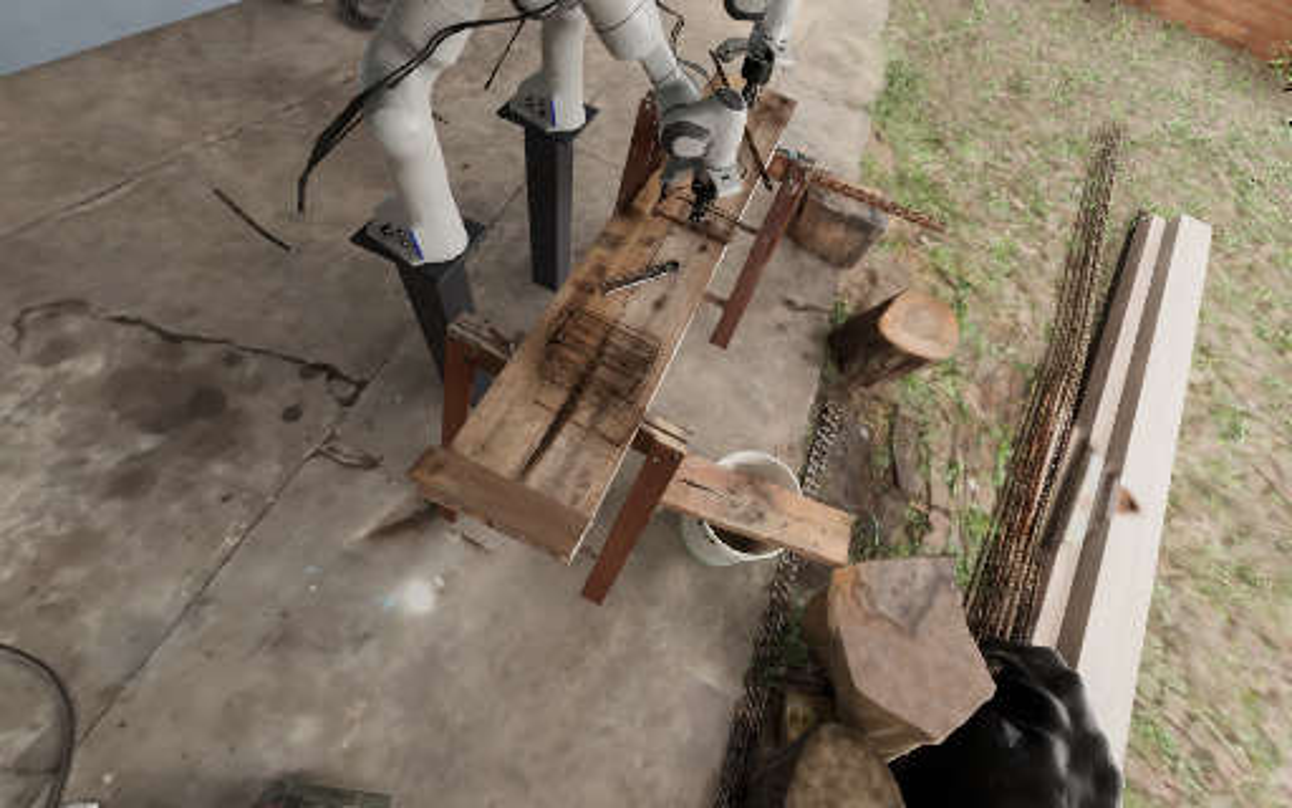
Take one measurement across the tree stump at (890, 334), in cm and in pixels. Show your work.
Real span ≈ 29.9 cm
Opposite edges: (876, 305), (910, 373)
Span in the image = √((910 - 876)² + (373 - 305)²) = 76 px
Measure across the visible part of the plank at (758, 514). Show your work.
Real span ≈ 15.8 cm
Opposite edges: (750, 537), (769, 484)
Span in the image = √((769 - 750)² + (537 - 484)²) = 56 px
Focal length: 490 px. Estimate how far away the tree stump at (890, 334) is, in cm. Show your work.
Distance from the camera = focal length · real span / span in the image = 490 · 29.9 / 76 = 192.8 cm
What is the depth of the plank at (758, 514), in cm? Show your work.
Distance from the camera = focal length · real span / span in the image = 490 · 15.8 / 56 = 138.2 cm
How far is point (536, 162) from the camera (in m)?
1.57
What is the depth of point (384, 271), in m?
1.99
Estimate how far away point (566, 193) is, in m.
1.70
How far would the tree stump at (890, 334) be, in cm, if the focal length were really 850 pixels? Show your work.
Distance from the camera = focal length · real span / span in the image = 850 · 29.9 / 76 = 334.4 cm
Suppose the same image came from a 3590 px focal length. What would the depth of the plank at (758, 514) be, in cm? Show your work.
Distance from the camera = focal length · real span / span in the image = 3590 · 15.8 / 56 = 1012.9 cm
